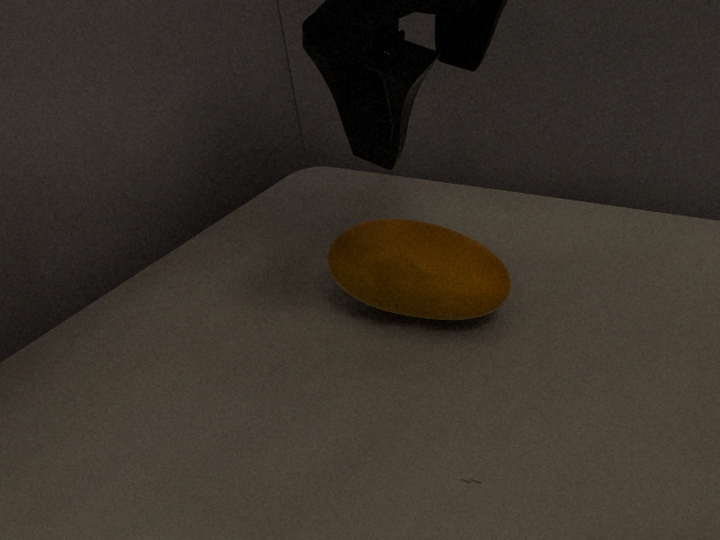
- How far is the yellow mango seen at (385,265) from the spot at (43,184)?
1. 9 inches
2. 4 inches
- 1
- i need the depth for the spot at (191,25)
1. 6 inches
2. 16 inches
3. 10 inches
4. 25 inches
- 4
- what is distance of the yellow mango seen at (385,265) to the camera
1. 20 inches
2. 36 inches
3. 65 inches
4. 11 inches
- 1
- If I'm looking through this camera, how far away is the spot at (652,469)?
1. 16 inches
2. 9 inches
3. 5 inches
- 1
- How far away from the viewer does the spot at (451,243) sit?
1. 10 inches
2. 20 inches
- 2
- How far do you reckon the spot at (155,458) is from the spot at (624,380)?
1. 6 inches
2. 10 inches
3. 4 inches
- 2
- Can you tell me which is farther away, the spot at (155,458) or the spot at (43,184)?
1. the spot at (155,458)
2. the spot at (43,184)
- 2
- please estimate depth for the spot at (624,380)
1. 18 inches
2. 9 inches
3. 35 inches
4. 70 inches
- 1
